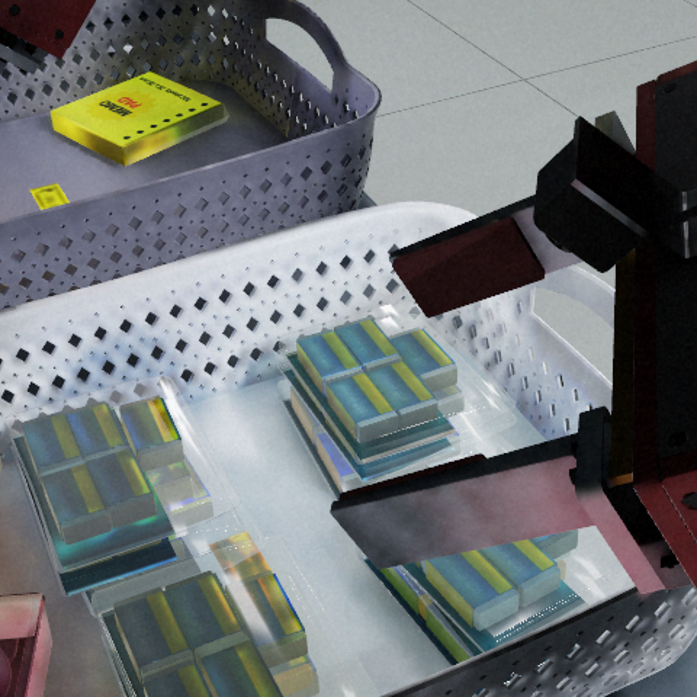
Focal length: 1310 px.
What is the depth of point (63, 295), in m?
0.567
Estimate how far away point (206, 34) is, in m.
0.890
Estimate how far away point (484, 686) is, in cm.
41.5
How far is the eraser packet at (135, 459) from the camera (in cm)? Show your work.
True size ≈ 7.2 cm
Endpoints: (33, 495), (204, 435)
Size in pixels = √((204 - 33)² + (495 - 435)²) = 181 px
Distance from the camera = focal length × true size / size in pixels = 1310 × 7.2 / 181 = 52.1 cm
